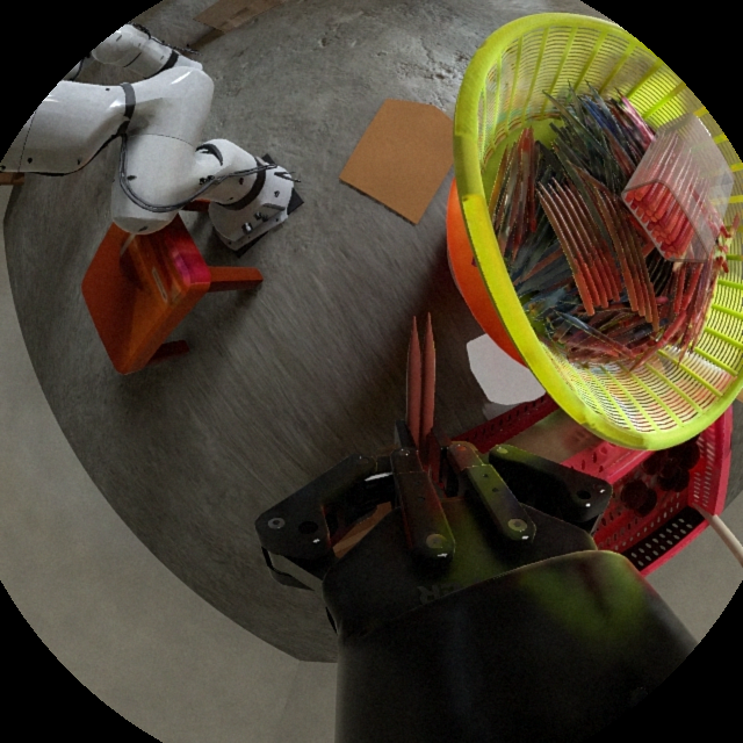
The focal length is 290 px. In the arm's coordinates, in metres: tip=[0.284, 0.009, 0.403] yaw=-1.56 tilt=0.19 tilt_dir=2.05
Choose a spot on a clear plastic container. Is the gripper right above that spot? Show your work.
Clear plastic container: at (636, 181)
Going straight down, the gripper lands at: (414, 322)
Gap right in the picture ≈ 0.219 m
Gap up in the picture ≈ 0.210 m
Picture right, in the arm's axes = (cos(yaw), sin(yaw)) = (cos(-1.56), sin(-1.56)) = (0.011, -1.000)
Picture up, in the arm's axes = (-sin(yaw), cos(yaw)) = (1.000, 0.011)
Move = gap right × picture right + gap up × picture up = 0.219 × (0.011, -1.000) + 0.210 × (1.000, 0.011) = (0.212, -0.217) m
New position = tip + move = (0.284, 0.009) + (0.212, -0.217) = (0.496, -0.208) m
Length of the move = √(0.212² + (-0.217)²) = 0.303 m
Lined up (within 0.02 m)? 0.303 ≥ 0.02, so no
